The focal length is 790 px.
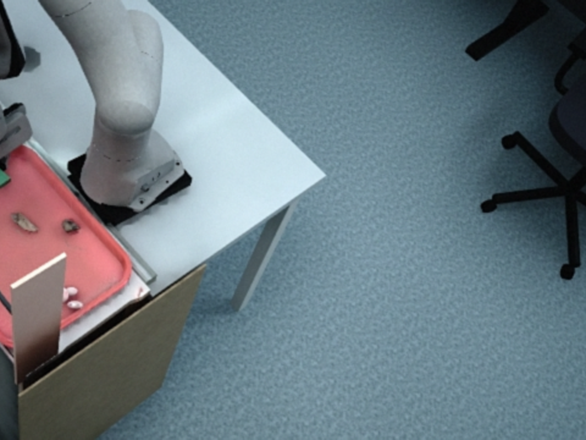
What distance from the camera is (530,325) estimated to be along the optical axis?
8.970 ft

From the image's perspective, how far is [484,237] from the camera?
9.490 feet

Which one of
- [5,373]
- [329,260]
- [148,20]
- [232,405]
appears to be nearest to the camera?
[148,20]

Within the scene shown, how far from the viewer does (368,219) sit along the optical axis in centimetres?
279.1

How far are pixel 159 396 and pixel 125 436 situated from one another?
0.15m

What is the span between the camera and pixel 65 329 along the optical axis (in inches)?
58.81

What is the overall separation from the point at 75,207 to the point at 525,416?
5.372 feet

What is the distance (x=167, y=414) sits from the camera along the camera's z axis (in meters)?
2.22

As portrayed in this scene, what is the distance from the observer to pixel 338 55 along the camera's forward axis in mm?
3207

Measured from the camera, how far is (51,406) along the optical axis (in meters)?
1.61

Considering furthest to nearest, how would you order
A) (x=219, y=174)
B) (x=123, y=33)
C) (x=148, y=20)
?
(x=219, y=174) → (x=148, y=20) → (x=123, y=33)

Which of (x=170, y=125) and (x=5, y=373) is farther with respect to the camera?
(x=170, y=125)

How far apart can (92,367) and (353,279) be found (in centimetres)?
119.7

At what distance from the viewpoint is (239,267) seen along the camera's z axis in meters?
2.54

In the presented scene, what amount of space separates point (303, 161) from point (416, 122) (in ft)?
4.35

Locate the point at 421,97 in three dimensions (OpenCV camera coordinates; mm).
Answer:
(522, -498, 3207)

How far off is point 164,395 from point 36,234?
2.726 ft

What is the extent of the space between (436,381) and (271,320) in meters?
0.56

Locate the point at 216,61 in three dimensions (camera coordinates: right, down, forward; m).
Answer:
(-0.291, -0.603, 3.004)

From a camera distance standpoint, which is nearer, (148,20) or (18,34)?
(148,20)

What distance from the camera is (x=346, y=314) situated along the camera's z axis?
8.383 feet

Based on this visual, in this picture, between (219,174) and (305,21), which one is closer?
(219,174)

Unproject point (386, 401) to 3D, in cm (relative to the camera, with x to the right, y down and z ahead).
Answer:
(28.7, 55.7, 242.7)
